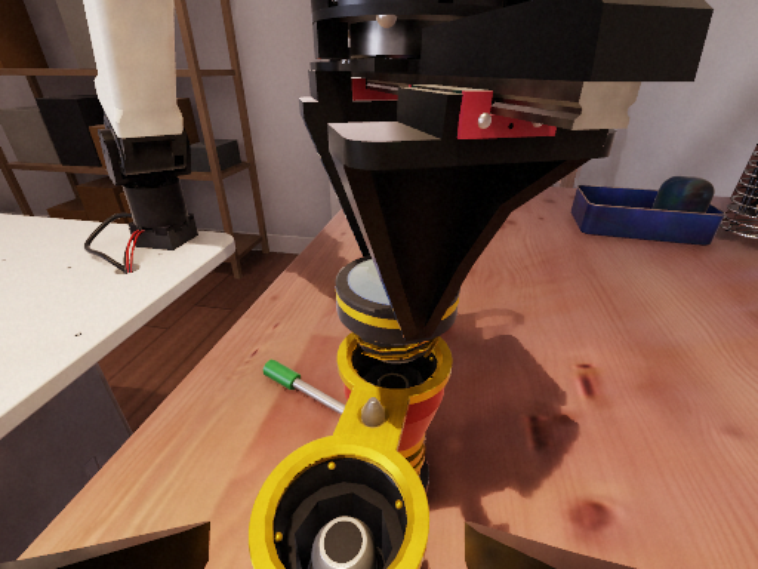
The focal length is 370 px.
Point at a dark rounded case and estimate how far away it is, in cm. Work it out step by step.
Position in the image: (684, 188)
Endpoints: (682, 211), (685, 176)
Apparent size = √((685 − 682)² + (211 − 176)²) = 35 px
Real size ≈ 4.7 cm
Depth = focal length × real size / apparent size = 370 × 4.7 / 35 = 49.7 cm
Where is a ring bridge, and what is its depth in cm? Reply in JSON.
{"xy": [262, 529], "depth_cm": 10.8}
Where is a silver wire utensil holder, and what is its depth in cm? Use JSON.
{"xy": [748, 214], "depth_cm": 51.1}
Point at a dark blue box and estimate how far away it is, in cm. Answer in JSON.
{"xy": [598, 206], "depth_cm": 53.3}
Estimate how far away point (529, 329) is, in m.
0.355
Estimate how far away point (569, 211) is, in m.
0.651
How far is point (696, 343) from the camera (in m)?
0.338
